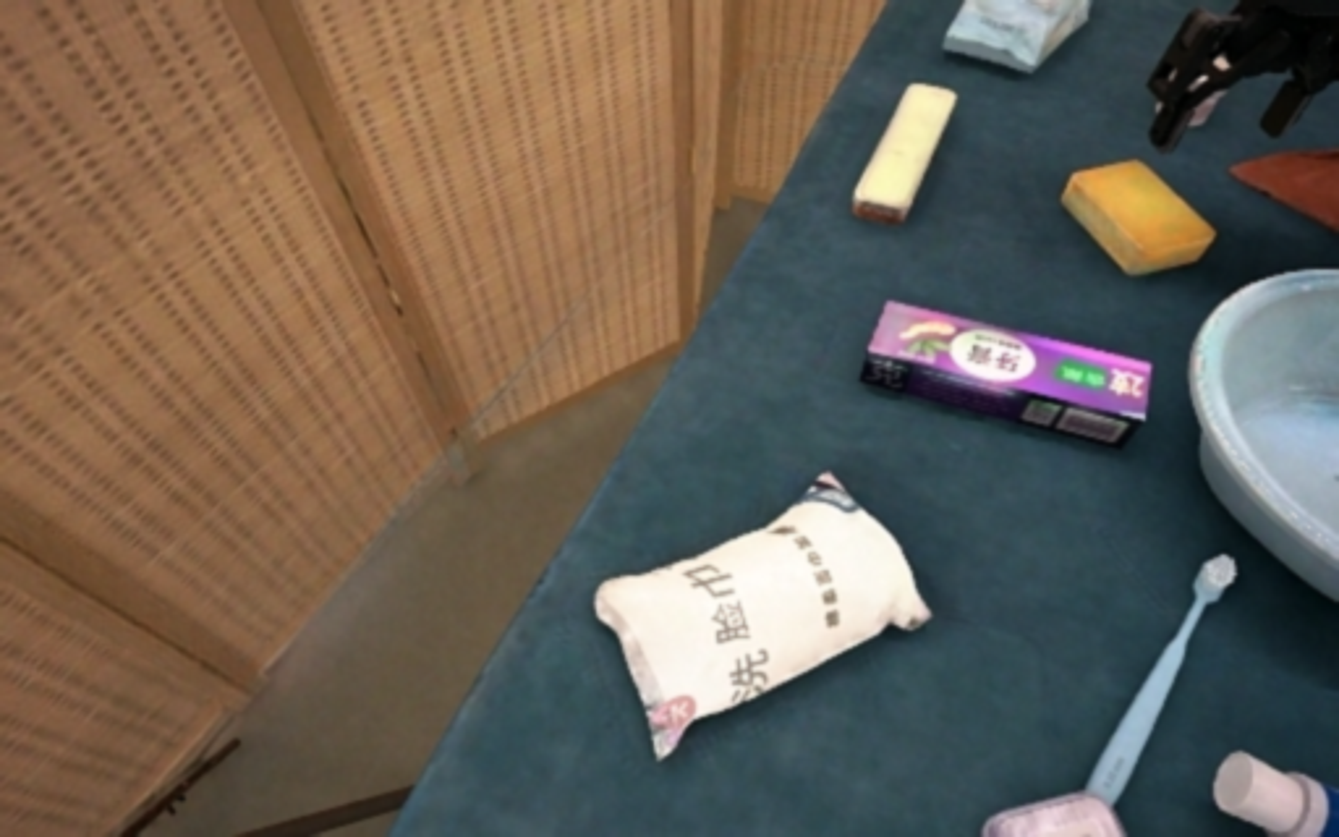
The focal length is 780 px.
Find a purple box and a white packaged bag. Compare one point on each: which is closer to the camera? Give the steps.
Purple box: at (1115, 383), depth ≈ 54.7 cm
White packaged bag: at (788, 571), depth ≈ 46.5 cm
Compare the depths: 46.5 < 54.7
Closer to the camera: white packaged bag
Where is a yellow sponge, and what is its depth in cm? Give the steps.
Position in the image: (1149, 205)
Edge pixels: (1089, 170), (1183, 263)
Size in the image = √((1183 − 1089)² + (263 − 170)²) = 132 px
True size ≈ 11.4 cm
Distance = focal length × true size / size in the image = 780 × 11.4 / 132 = 67.4 cm
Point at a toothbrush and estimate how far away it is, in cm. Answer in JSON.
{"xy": [1123, 757], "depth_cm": 43.3}
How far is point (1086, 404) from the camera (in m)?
0.537
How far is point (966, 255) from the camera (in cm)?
68.2
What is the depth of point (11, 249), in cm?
69.9
